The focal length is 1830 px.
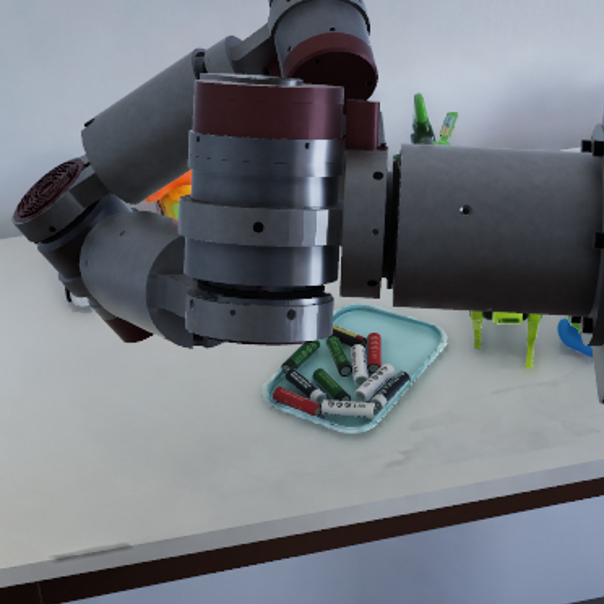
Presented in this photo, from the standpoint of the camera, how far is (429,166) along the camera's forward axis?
1104mm

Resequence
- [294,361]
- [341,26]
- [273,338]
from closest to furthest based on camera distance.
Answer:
[273,338], [341,26], [294,361]

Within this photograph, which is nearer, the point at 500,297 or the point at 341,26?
the point at 500,297

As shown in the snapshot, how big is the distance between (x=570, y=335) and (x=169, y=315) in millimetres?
630

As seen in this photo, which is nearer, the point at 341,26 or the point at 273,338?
the point at 273,338

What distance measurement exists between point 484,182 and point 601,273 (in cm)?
8.9

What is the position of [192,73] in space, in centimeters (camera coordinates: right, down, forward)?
(-7.8, -16.3, 130.5)

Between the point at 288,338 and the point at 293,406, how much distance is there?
0.606 m

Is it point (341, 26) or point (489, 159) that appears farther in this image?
point (341, 26)

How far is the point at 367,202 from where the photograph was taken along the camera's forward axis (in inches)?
43.22

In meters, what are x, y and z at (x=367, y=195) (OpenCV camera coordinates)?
(0.040, -0.064, 1.099)

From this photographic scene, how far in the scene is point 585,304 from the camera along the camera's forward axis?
43.78 inches

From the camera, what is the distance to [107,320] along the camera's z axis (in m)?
1.419

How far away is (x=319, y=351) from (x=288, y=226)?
703 mm

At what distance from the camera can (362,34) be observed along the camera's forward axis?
1.265 m

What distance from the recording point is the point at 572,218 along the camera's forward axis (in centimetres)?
108.8

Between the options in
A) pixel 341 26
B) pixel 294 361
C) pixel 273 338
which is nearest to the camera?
pixel 273 338

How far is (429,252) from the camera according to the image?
1.094 m

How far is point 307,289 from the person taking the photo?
113.9 centimetres

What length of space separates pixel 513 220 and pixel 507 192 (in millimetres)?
18

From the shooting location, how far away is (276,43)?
1.284m

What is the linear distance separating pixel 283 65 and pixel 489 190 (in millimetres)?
232

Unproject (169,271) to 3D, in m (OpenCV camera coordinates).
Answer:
(-0.089, -0.020, 1.228)
